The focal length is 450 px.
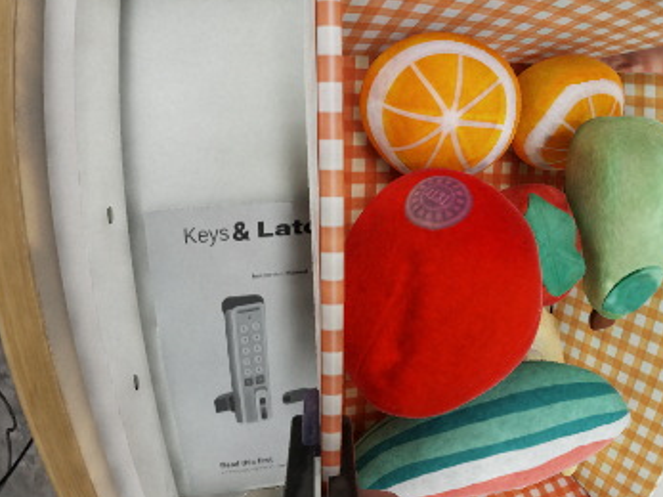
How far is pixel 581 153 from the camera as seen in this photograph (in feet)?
0.460

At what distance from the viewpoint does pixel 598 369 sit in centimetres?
20.4

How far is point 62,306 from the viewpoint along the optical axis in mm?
150

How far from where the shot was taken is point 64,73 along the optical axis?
136 millimetres

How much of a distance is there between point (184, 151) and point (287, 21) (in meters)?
0.096

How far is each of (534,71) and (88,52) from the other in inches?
7.23

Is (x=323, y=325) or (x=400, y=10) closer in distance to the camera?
(x=323, y=325)

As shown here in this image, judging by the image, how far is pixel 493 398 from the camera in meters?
0.143

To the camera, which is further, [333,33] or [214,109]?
[214,109]

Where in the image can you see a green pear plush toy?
(644, 180)

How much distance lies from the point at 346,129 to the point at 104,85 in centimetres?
11.8

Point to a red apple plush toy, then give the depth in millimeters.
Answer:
(449, 249), 116 millimeters

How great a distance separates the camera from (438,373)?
0.372 feet

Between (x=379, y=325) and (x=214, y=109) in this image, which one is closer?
(x=379, y=325)

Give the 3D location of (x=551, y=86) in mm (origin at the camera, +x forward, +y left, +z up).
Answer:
(155, -86, 64)

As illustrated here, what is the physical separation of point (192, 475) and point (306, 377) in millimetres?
117

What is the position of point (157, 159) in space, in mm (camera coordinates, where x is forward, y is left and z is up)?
(238, 98, 51)

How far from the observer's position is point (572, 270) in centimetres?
15.7

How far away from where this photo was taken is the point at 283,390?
294 mm

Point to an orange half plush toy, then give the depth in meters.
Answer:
(402, 94), 0.142 meters
